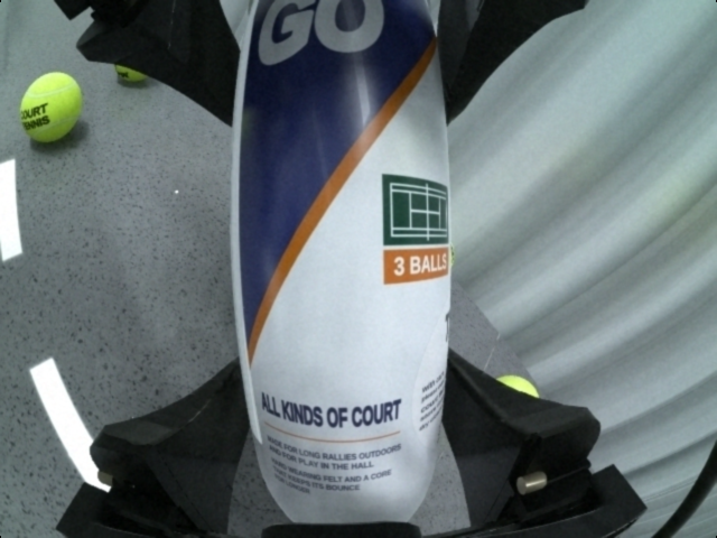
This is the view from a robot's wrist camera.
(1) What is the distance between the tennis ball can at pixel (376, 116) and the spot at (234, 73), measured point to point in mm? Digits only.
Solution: 65
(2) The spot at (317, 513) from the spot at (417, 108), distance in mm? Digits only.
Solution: 126
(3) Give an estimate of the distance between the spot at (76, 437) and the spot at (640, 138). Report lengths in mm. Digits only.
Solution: 563
